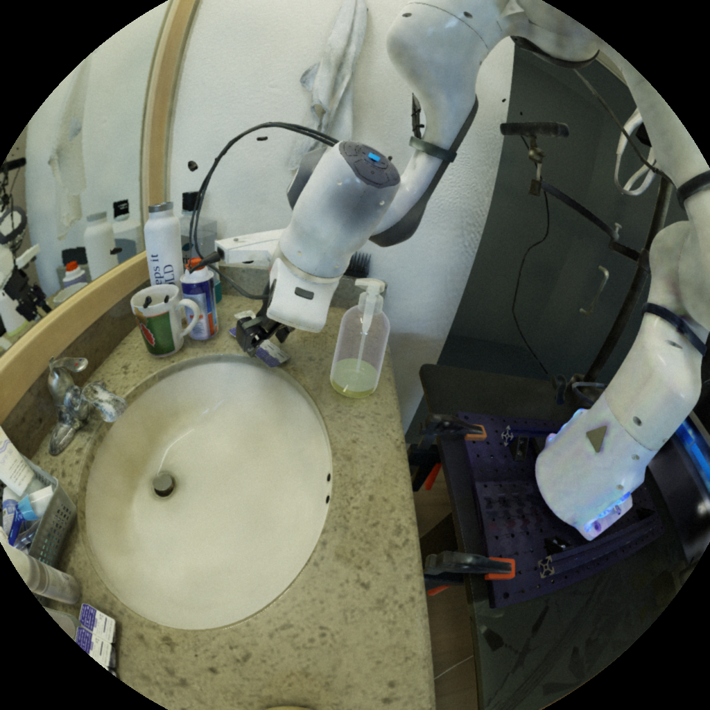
the depth at the spot at pixel (384,306)?
Answer:
About 0.675 meters
I want to know how far the gray towel at (341,55) is from the camera.
Answer:
About 0.284 meters
What's the straight distance from the clear soap dispenser bottle at (354,367) over to the spot at pixel (353,295)?
Answer:
About 0.297 meters
Is the clear soap dispenser bottle at (354,367) less than 0.49 meters from the camera?
Answer:
Yes
Report the depth difference of the spot at pixel (401,120) with respect to the spot at pixel (215,535).
Answer:
About 0.096 meters
dist the mug at (153,322) to the spot at pixel (258,102)?
Answer:
About 0.493 meters
Of the two, the spot at pixel (353,295) and the mug at (153,322), which one is farther back?
Answer:
The spot at pixel (353,295)
If I drew a straight line from the gray towel at (341,55) to the spot at pixel (401,120), how long would it be?
Answer:
About 0.188 meters
